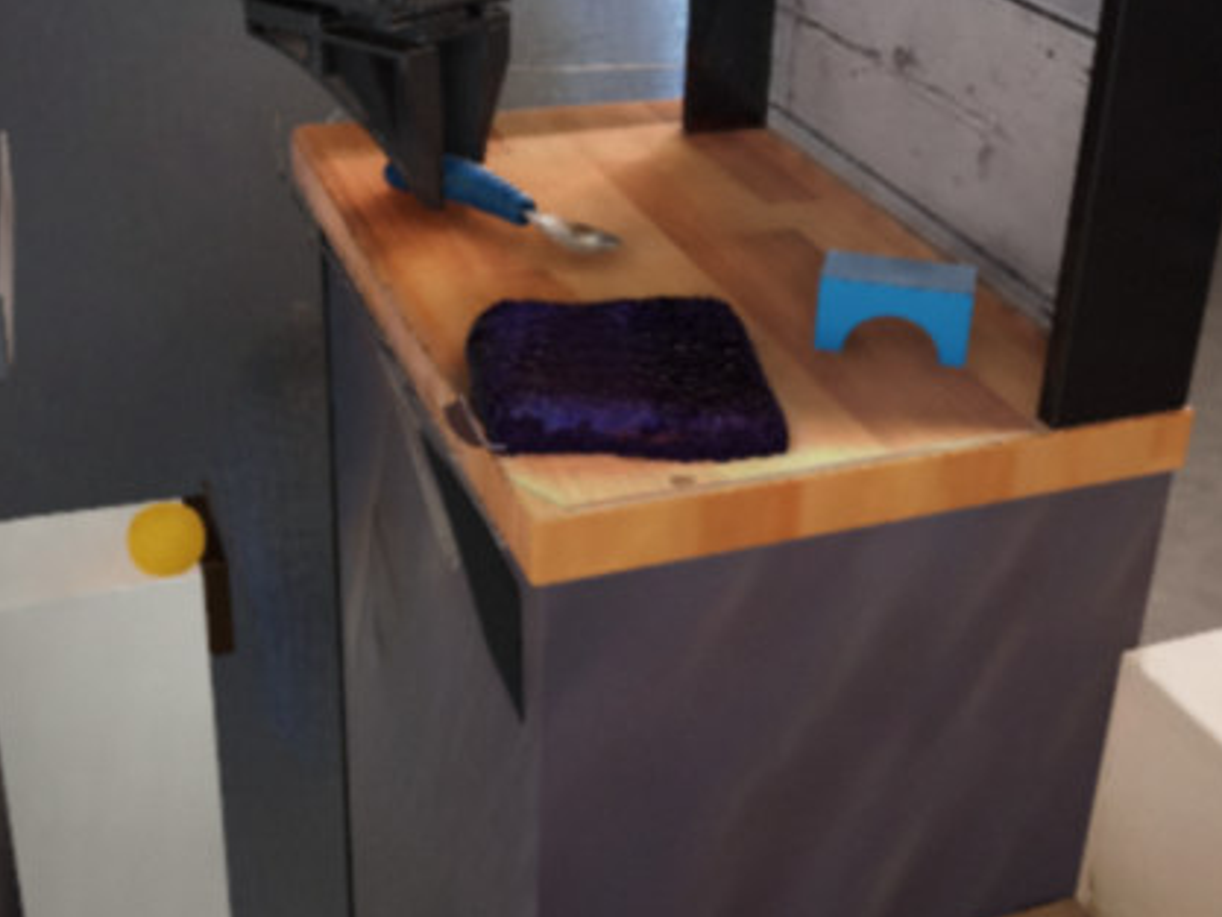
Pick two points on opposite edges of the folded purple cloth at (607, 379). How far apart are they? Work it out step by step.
Physical span ≈ 10.5 cm
Edge pixels: (472, 379), (767, 379)
Apparent span = 767 - 472 = 295 px
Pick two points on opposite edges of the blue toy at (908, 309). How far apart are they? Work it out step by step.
Physical span ≈ 5.8 cm
Edge pixels: (818, 298), (969, 317)
Apparent span = sqrt((969 - 818)^2 + (317 - 298)^2) = 152 px
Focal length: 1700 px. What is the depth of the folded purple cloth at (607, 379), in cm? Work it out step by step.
Depth = focal length * physical span / apparent span = 1700 * 10.5 / 295 = 60.5 cm
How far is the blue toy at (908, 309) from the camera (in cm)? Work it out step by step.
Depth = focal length * physical span / apparent span = 1700 * 5.8 / 152 = 64.9 cm
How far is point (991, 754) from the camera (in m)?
0.670
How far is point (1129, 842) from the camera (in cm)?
68.1
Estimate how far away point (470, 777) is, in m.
0.682
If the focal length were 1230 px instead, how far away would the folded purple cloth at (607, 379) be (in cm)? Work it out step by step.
Depth = focal length * physical span / apparent span = 1230 * 10.5 / 295 = 43.8 cm
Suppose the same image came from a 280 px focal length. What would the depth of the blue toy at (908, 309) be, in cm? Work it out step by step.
Depth = focal length * physical span / apparent span = 280 * 5.8 / 152 = 10.7 cm
